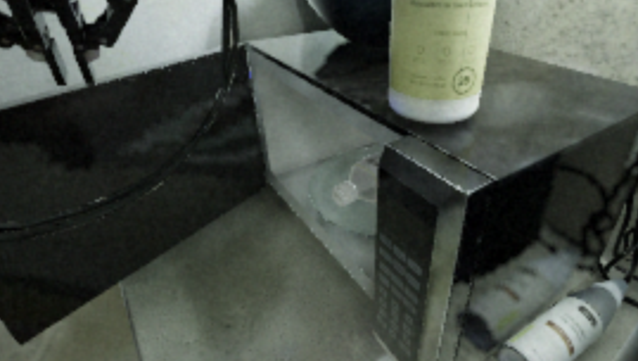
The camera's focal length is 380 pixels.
the depth at pixel [297, 10]? Use m.

0.656 m.

Pixel [48, 51] to pixel [572, 338], how far? Use m.

0.577 m.

Report the depth value at pixel [572, 338]. Use m.

0.389 m.

What is the distance between the camera and pixel [48, 51]? Use m.

0.349 m.

Which is closer: pixel [449, 231], pixel [570, 319]?

Pixel [449, 231].

Tell me how far into the scene pixel [13, 191] sits, measured from the camera. Use m.

0.427 m.

